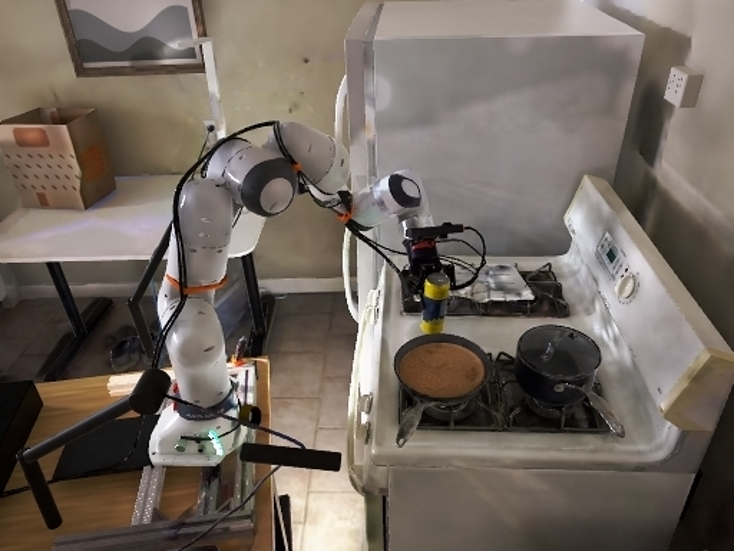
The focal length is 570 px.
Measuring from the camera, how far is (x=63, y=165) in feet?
7.963

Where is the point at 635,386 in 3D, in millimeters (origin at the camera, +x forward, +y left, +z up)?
(1216, -573, -237)

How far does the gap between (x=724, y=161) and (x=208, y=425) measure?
4.200 feet

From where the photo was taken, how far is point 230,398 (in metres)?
1.261

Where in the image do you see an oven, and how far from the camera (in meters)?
(376, 530), 1.265 meters

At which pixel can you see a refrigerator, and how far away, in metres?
[364,73], 1.493 metres

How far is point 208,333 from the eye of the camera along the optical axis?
1074 mm

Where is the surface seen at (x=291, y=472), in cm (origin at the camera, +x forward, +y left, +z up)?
(219.3, 28.9, -75.8)

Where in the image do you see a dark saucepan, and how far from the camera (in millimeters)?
[572,395], 1141 millimeters

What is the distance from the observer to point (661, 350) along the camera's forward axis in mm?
1056

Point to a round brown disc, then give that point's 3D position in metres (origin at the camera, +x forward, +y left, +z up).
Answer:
[433, 363], at (1.240, -0.145, -0.192)

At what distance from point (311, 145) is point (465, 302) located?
27.47 inches

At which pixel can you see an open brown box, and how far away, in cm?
(75, 148), 239.4 cm

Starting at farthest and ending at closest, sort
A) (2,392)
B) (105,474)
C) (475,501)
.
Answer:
(2,392) → (105,474) → (475,501)

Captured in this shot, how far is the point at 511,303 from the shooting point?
5.099ft

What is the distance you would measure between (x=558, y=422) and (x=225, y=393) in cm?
71.7

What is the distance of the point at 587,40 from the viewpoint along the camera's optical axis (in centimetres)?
141.7

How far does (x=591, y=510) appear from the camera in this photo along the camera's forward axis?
1163 millimetres

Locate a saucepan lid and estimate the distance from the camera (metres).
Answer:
(578, 353), 1.158 metres

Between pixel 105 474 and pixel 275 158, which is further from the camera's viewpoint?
pixel 105 474

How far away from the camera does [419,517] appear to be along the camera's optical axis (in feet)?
3.974

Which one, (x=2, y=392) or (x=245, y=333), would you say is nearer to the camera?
(x=2, y=392)

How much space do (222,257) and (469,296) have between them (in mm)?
684
